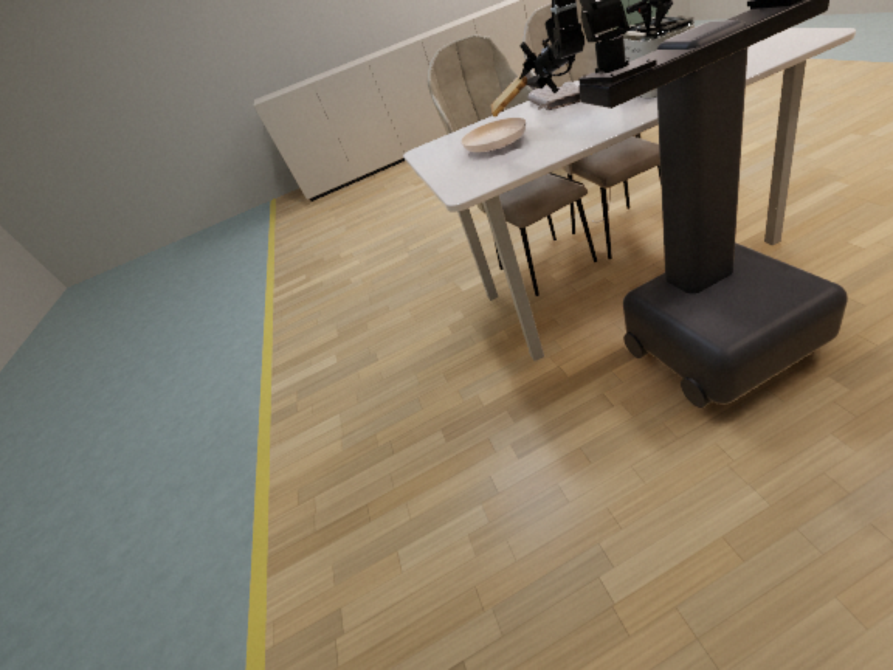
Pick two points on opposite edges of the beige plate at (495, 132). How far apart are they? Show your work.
Real size: about 23.2 cm
Opposite edges: (463, 145), (525, 125)
Size in the image = sqrt((525 - 463)^2 + (145 - 125)^2) = 65 px
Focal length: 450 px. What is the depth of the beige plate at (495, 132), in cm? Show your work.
Depth = focal length * real size / size in the image = 450 * 23.2 / 65 = 160.6 cm
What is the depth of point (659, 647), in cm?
99.2
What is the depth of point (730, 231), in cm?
133.7
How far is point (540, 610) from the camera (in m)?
1.112
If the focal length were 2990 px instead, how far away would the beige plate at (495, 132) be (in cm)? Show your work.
Depth = focal length * real size / size in the image = 2990 * 23.2 / 65 = 1067.2 cm
